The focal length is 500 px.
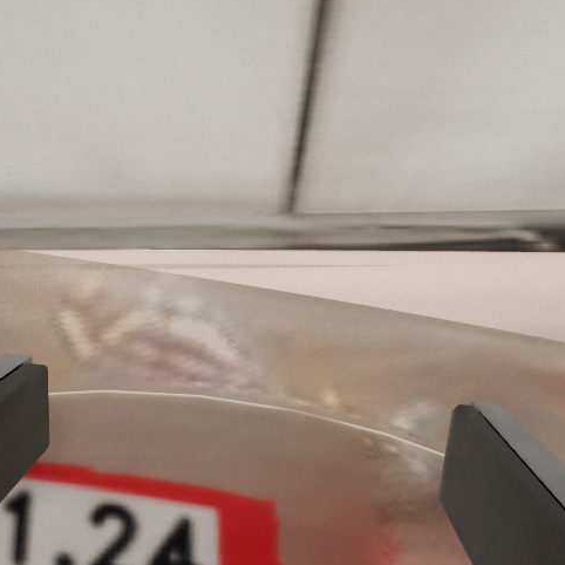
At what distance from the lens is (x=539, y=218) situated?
0.640 feet

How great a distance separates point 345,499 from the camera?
4.13 inches

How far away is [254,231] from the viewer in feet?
0.604

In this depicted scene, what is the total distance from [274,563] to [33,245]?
5.35 inches

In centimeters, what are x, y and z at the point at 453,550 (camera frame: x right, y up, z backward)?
(3.6, -5.7, -10.3)

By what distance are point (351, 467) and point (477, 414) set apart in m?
0.046

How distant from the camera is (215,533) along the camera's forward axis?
99mm

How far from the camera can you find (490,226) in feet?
0.630

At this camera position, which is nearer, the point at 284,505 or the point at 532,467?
the point at 532,467

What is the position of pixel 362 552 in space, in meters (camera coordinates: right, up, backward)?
(0.017, -0.056, -0.100)

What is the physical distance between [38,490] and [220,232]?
10.7 cm

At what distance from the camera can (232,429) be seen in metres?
0.111

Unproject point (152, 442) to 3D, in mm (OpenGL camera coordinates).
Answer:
(-29, -36, -107)

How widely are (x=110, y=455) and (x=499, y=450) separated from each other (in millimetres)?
79

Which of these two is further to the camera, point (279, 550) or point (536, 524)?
point (279, 550)

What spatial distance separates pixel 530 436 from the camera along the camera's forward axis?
2.63 inches

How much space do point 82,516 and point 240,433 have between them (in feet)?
0.122

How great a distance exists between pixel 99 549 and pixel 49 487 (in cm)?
1.7

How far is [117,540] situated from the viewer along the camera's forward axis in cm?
9.6

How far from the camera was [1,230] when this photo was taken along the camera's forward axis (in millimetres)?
177
